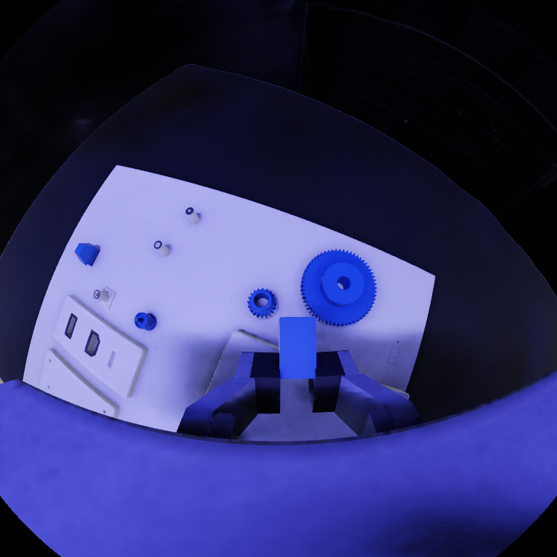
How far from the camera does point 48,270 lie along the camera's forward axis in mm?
206

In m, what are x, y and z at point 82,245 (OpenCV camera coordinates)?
(-0.188, -0.032, 0.179)

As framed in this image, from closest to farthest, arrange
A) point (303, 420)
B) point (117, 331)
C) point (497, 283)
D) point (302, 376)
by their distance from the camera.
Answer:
point (302, 376) < point (303, 420) < point (117, 331) < point (497, 283)

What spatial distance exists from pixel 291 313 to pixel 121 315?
15.3cm

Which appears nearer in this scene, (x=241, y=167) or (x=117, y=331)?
(x=117, y=331)

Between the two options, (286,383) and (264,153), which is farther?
(264,153)

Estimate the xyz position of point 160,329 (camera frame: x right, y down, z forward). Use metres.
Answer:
(-0.100, 0.043, 0.186)

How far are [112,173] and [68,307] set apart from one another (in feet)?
0.549

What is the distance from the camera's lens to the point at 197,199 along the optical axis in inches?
8.64

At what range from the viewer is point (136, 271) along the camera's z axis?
20.0 centimetres

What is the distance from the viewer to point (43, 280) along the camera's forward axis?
20.3 cm

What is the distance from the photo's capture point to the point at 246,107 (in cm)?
26.7

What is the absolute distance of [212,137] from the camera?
0.823 feet

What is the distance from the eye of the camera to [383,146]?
247mm

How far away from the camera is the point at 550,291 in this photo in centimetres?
19.9

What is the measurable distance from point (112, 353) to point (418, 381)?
0.273 metres

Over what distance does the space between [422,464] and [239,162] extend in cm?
27.1
